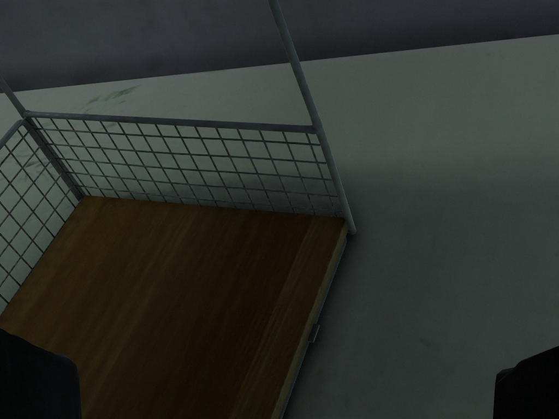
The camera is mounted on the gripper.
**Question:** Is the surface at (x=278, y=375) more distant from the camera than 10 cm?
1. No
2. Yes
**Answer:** 2

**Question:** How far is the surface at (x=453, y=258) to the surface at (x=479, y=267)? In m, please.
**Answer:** 0.014 m

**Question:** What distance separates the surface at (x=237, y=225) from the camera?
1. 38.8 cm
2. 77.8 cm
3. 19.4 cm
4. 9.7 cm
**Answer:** 1

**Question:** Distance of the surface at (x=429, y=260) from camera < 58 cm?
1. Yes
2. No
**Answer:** 1

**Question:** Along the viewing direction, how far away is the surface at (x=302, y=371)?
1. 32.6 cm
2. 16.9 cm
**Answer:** 1

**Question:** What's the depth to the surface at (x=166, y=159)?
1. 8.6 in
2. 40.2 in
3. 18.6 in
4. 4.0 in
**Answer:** 3

